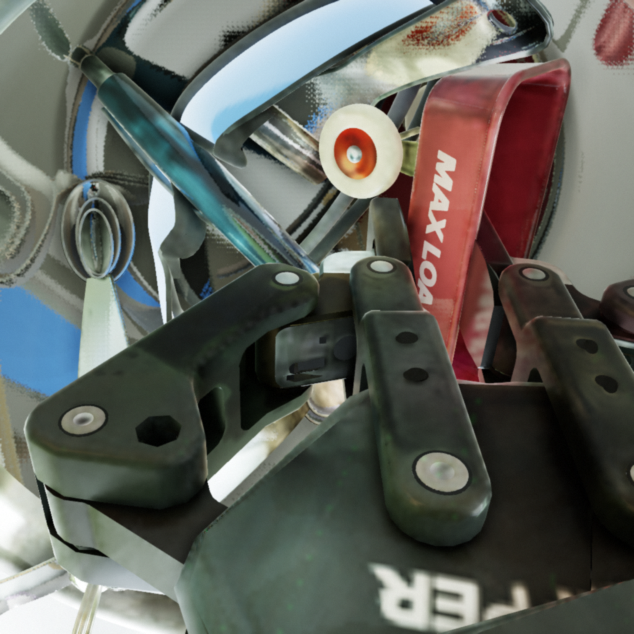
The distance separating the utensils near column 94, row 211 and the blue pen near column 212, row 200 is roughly 4.6 cm.
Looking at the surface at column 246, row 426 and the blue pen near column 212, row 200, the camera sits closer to the surface at column 246, row 426.
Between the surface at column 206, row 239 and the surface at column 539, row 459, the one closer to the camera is the surface at column 539, row 459.
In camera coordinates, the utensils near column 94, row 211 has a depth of 19.1 cm.
